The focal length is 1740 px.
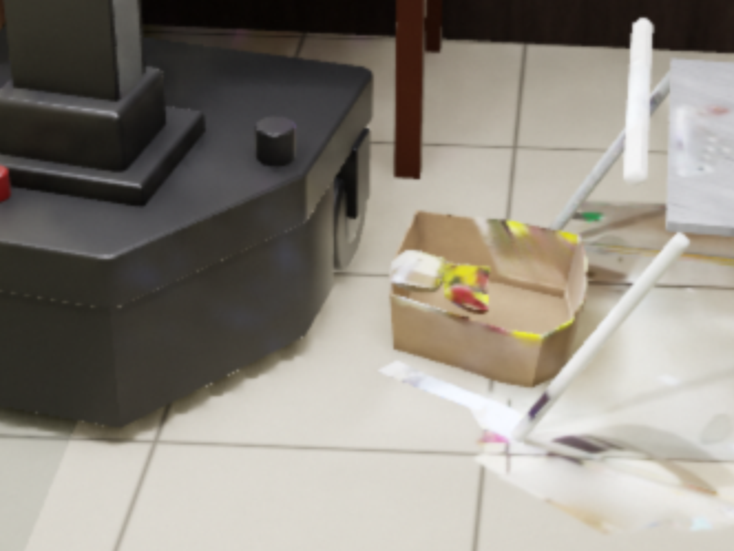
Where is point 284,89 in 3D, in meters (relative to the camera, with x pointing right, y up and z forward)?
(-0.117, 0.262, 2.454)

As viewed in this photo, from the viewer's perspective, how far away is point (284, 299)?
2.32m

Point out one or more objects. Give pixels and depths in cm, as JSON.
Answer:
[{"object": "open cardboard box", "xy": [494, 288], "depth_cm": 253.9}]

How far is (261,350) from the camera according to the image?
7.656 feet

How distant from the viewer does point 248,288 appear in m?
2.27

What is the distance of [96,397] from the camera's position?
219.2 cm

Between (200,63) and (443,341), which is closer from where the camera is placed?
(443,341)

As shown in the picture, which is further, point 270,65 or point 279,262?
point 270,65

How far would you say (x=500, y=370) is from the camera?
2.33 m

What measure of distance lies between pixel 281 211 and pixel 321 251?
6.56 inches

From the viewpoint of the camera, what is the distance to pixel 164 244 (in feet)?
6.97

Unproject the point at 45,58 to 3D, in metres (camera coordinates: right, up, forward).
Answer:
(-0.400, 0.269, 2.172)

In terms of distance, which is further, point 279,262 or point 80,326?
point 279,262

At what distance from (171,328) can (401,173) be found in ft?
2.39

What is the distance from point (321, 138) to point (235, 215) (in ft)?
0.68

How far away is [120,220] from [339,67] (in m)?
0.51

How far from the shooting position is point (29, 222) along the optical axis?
2141mm

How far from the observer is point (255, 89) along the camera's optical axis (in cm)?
245.4
